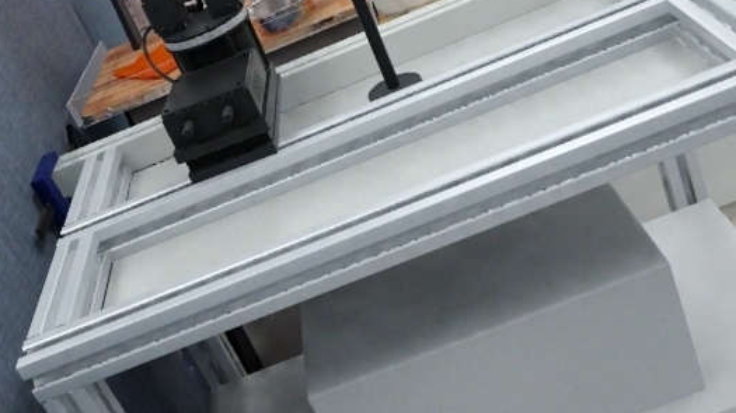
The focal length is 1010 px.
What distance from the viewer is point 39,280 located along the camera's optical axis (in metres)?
1.07

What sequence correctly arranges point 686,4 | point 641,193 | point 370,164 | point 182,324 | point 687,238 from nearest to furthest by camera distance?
point 182,324 < point 686,4 < point 370,164 < point 687,238 < point 641,193

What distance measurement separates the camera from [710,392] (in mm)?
979

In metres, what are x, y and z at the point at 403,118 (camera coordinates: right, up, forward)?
(0.033, 0.083, 0.950)

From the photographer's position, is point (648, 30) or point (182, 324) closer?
point (182, 324)

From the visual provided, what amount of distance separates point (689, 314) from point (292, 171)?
0.45 metres

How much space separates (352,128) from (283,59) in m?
0.38

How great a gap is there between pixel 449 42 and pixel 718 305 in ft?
1.32

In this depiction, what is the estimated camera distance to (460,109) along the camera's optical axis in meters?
0.95

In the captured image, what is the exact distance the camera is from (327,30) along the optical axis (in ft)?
4.21

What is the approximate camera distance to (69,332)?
0.82 metres

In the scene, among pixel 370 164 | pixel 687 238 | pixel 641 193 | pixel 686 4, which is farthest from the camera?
pixel 641 193

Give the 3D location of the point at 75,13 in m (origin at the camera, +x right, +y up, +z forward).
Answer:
(-0.448, 0.296, 1.520)

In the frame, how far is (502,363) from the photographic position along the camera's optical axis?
0.94m

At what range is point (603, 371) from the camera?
0.96 meters

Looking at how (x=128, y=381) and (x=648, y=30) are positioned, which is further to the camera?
(x=128, y=381)

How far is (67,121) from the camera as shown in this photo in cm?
132.6

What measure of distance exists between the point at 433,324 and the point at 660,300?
8.14 inches

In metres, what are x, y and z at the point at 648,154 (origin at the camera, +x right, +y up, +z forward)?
(0.213, 0.040, 0.774)

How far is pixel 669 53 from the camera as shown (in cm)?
92.2

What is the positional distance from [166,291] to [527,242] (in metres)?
0.38

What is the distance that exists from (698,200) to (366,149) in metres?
0.49

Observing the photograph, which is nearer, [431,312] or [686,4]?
[686,4]
